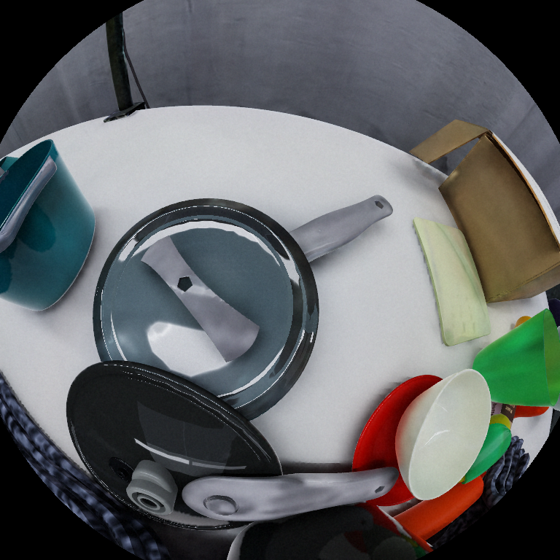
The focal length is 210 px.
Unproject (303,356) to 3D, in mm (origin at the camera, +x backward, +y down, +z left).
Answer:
(-86, 32, -10)

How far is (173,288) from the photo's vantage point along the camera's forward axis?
0.073 meters

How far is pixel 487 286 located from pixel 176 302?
0.275 m

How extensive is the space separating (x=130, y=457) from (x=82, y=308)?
10.6cm

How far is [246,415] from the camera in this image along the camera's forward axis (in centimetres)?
7.4

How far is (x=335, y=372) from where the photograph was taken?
116 millimetres

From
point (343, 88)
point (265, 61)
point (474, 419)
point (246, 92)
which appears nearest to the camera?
point (474, 419)

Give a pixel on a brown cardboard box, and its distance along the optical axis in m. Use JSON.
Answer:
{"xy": [491, 195], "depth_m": 0.135}

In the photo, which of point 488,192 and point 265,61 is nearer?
point 488,192

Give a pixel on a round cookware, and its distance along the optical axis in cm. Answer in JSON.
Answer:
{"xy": [259, 309], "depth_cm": 9.4}

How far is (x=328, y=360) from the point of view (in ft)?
0.389

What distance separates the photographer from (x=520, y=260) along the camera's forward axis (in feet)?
0.356

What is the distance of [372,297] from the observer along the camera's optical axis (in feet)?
0.455

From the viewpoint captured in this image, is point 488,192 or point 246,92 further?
point 246,92

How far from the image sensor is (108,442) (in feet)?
0.179

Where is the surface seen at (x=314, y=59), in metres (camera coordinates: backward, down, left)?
(-0.268, -0.452, -0.071)

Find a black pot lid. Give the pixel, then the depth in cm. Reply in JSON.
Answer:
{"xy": [151, 449], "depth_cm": 5.7}

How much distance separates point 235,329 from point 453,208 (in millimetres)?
284

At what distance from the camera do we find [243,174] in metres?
0.166

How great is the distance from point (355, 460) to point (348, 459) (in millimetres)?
16

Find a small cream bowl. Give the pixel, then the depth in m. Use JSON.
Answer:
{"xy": [429, 427], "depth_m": 0.100}
